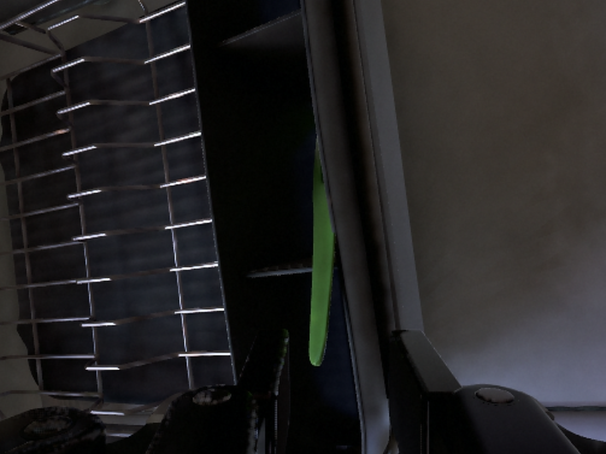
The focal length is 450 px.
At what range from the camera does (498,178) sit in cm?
27.1

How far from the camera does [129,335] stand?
0.38m

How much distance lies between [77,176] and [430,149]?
0.897 ft

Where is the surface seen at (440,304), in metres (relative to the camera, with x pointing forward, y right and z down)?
(0.289, 0.089, 0.050)

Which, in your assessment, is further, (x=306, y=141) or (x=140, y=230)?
(x=140, y=230)

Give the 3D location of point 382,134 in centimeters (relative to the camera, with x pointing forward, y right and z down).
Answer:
(21.0, 3.8, -4.4)

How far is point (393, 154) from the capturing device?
0.22 metres

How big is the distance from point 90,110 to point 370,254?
0.32 meters

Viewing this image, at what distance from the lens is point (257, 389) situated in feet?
0.23

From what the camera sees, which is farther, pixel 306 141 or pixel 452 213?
pixel 452 213

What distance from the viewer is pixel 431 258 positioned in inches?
11.43

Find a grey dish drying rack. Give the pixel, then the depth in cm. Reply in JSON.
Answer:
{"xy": [94, 257], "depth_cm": 39.8}

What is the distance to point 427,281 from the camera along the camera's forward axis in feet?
0.96

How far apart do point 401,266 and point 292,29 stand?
11.5 centimetres

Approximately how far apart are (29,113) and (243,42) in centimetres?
34.0

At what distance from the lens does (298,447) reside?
20.4 centimetres

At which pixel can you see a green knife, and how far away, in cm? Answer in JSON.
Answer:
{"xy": [317, 316], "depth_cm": 14.0}

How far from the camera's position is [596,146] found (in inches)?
9.77

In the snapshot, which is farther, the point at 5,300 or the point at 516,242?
the point at 5,300
